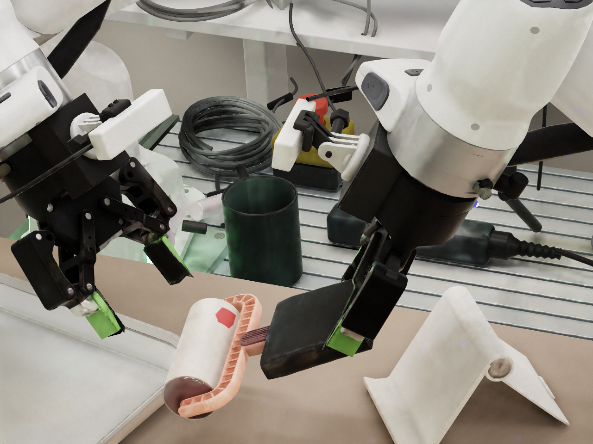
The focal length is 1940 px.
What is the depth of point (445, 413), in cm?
155.7
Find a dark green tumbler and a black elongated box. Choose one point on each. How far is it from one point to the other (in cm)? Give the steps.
Dark green tumbler: at (258, 249), depth ≈ 201.5 cm
Black elongated box: at (480, 239), depth ≈ 204.3 cm
Difference in the image plane ≈ 23.4 cm
Depth difference = 204.3 - 201.5 = 2.8 cm
Straight-line distance = √(difference in the image plane² + depth difference²) = √(23.4² + 2.8²) = 23.6 cm
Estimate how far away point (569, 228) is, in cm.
211.8
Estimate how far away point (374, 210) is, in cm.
141.9
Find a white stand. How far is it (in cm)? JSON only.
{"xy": [447, 334], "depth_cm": 159.4}
